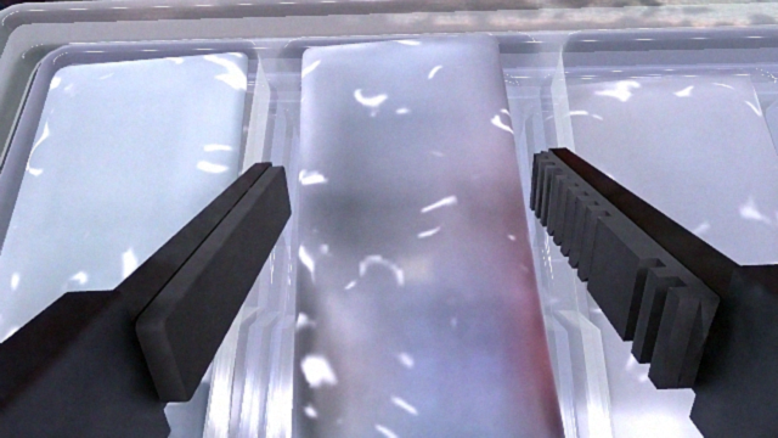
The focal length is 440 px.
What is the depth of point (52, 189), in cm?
11.8
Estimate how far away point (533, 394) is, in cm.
9.5
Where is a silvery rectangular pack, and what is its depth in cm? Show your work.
Pixel: (417, 147)
Edges: (296, 239), (529, 239)
Apparent size = 529 − 296 = 233 px
True size ≈ 5.8 cm
Distance from the camera = focal length × true size / apparent size = 440 × 5.8 / 233 = 11.0 cm
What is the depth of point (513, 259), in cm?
10.5
